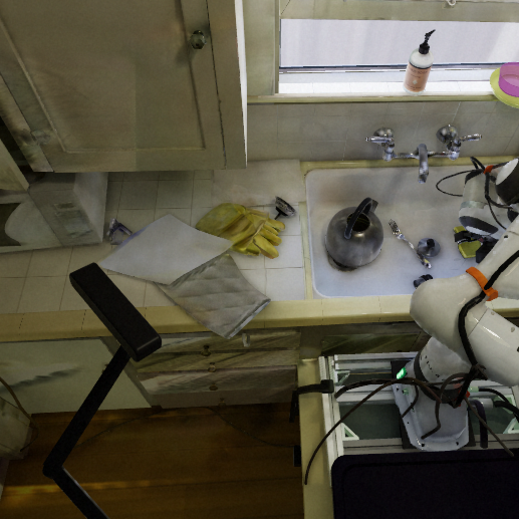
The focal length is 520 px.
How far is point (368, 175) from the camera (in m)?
1.761
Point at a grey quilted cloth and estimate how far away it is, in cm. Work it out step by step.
Location: (226, 293)
Endpoints: (188, 313), (237, 267)
Apparent size = √((237 − 188)² + (313 − 267)²) = 67 px
Actual size ≈ 19.0 cm
Distance = focal length × actual size ÷ apparent size = 520 × 19.0 ÷ 67 = 147.5 cm
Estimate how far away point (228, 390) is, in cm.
185.4
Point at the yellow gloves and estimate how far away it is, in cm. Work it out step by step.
Location: (264, 230)
Endpoints: (199, 219), (281, 239)
Apparent size = √((281 − 199)² + (239 − 219)²) = 84 px
Actual size ≈ 25.0 cm
Distance = focal length × actual size ÷ apparent size = 520 × 25.0 ÷ 84 = 154.8 cm
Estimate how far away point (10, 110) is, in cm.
104.9
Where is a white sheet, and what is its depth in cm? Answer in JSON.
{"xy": [135, 257], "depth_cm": 147.4}
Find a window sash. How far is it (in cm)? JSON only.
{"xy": [385, 8], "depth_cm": 134.6}
